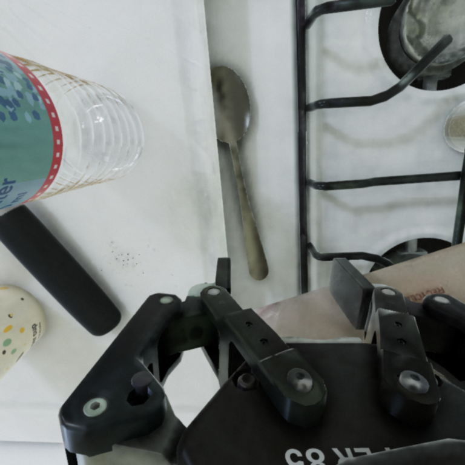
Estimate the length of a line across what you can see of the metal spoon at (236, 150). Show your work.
Physical span: about 17.5 cm
Edges: (227, 66), (250, 276)
Span in pixels = sqrt((250 - 227)^2 + (276 - 66)^2) = 211 px
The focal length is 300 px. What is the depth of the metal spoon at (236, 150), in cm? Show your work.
Distance from the camera = focal length * physical span / span in pixels = 300 * 17.5 / 211 = 24.9 cm
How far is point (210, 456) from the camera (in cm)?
6.1
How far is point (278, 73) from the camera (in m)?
0.23
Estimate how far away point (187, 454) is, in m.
0.06
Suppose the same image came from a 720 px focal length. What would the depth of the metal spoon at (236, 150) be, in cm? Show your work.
Distance from the camera = focal length * physical span / span in pixels = 720 * 17.5 / 211 = 59.7 cm
